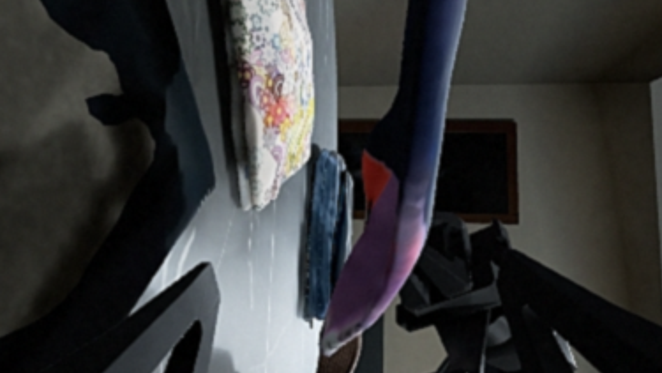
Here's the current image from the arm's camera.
1. What's the camera's distance to the blue folded jeans at (316, 267) in millimetres? Tell me briefly.
731 mm.
2. Give me the range from the camera to the spot at pixel (205, 290). (Unit: millimetres) Tell me briefly.
It's 103 mm away.
3. Estimate depth: the spot at pixel (219, 105). (Unit: millimetres) Tell me briefly.
360 mm or so.
4. Tell me how far into the scene the spot at pixel (198, 235) sits, measured from the camera. (Unit: millimetres) Tell me briefly.
It's roughly 330 mm from the lens.
